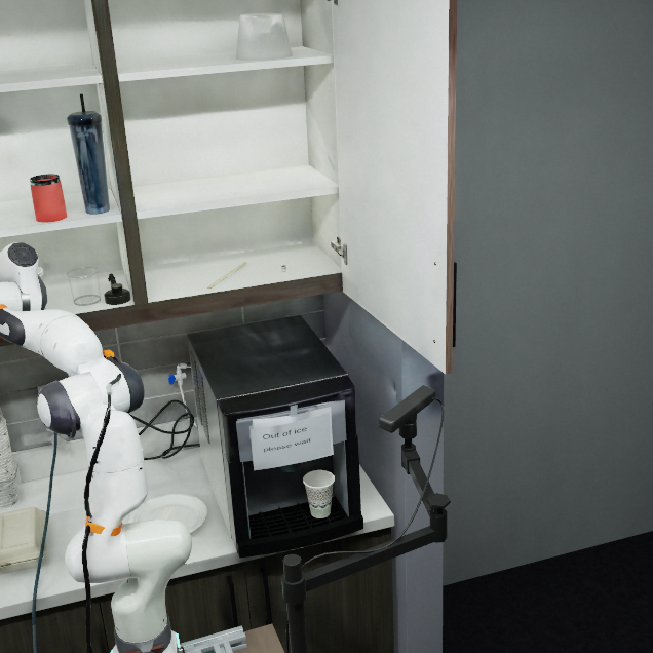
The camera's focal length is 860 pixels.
(1) What's the distance from my viewpoint to the clear container seen at (86, 282) in m? Leave out the unit.
Solution: 2.31
(2) Is the black boxy appliance seen at (279, 374) located more distant from the camera compared to the open cupboard door seen at (394, 88)? True or false?
Solution: True.
(3) how far the clear container seen at (86, 282) from the open cupboard door seen at (394, 88)
[m] Leave out the unit.
Solution: 0.97
(4) How much distance separates the camera from the surface at (401, 327) in m? Leave out the unit.
Solution: 2.17
(5) When you look at this photo, can you tell me which of the two, the surface at (353, 180) or the surface at (502, 347), is positioned farther away from the camera that took it?
Solution: surface at (502, 347)
(6) quick q: the surface at (79, 471) under 1.5 meters from the cam? True or false?
Solution: False.
(7) What is the distance between the camera and the surface at (7, 181) in m? Leave out the unit.
Solution: 2.40
(8) How much is the distance from the black boxy appliance seen at (279, 374) to the surface at (107, 250) in m? Leave out the unit.
Solution: 0.66
